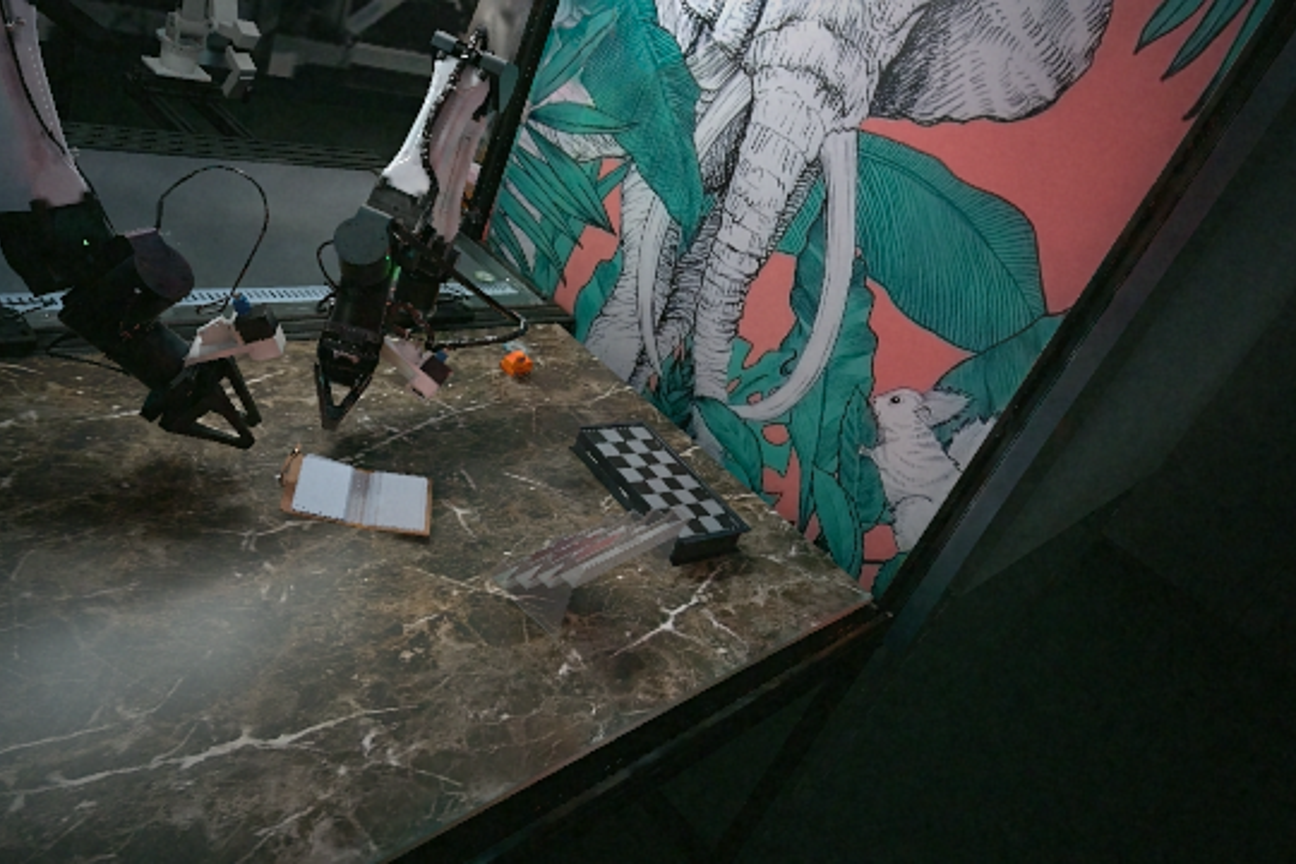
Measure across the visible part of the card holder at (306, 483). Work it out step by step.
Physical size ~ 16.2 cm
Edge pixels: (280, 476), (429, 513)
Size in the image = sqrt((429 - 280)**2 + (513 - 476)**2) = 154 px
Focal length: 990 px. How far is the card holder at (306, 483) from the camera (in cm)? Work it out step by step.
Distance = focal length * physical size / size in the image = 990 * 16.2 / 154 = 104.1 cm
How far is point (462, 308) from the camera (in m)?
1.55
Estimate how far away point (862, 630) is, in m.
1.31
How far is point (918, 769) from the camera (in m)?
2.29
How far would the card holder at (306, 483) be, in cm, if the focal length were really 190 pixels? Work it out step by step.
Distance = focal length * physical size / size in the image = 190 * 16.2 / 154 = 20.0 cm
